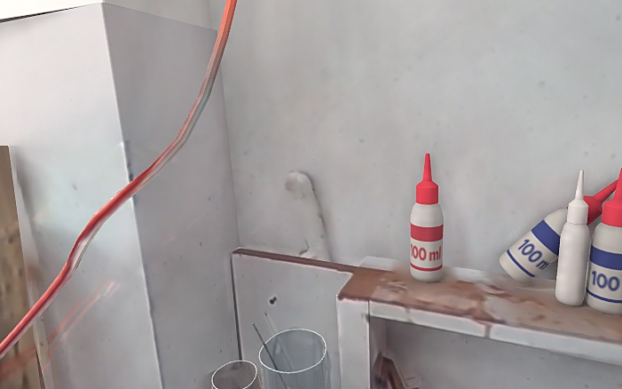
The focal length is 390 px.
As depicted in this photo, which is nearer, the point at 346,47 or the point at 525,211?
the point at 525,211

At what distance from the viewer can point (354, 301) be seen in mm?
442

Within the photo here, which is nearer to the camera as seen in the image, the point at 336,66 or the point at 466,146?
the point at 466,146

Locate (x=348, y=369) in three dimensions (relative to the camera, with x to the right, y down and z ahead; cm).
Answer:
(4.5, 20.7, 46.7)

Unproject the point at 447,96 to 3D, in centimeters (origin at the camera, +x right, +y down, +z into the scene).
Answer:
(16.2, -11.6, 44.9)

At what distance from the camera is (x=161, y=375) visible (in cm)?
49.2

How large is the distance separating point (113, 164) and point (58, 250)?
0.168 metres

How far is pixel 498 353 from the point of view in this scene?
0.468m

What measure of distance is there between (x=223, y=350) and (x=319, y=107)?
0.396m

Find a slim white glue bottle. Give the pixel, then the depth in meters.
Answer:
(573, 234), 0.374 meters

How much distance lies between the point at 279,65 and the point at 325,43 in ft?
0.237

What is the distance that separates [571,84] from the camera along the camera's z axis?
395 millimetres

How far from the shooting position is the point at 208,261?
56.5cm

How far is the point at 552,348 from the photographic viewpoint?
36.3cm

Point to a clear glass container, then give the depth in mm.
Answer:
(283,366), 516 mm

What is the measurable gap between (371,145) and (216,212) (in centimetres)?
24.8

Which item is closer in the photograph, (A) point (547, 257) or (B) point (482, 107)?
(A) point (547, 257)

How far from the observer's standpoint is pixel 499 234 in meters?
0.463

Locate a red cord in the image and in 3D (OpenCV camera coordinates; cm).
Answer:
[3,346], at (-28.2, 14.0, 37.0)

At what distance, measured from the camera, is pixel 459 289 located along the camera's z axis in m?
0.437
